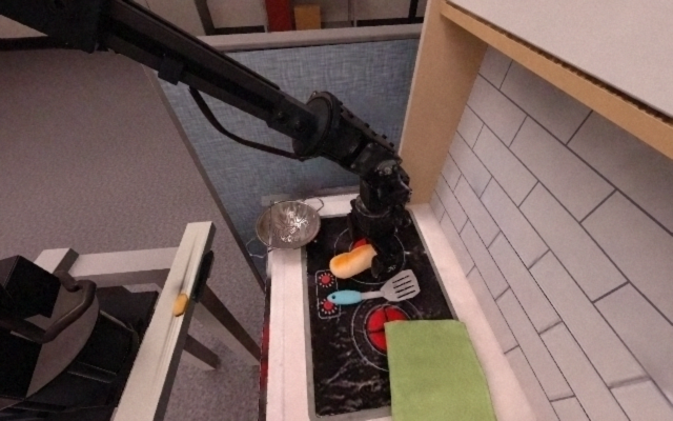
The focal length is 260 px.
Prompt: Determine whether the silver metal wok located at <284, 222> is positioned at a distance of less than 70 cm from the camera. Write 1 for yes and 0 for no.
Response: 1

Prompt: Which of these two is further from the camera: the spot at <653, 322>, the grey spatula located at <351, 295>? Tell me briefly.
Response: That would be the grey spatula located at <351, 295>.

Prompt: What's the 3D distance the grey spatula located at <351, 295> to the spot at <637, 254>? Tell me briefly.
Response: Estimated: 26.4 cm.

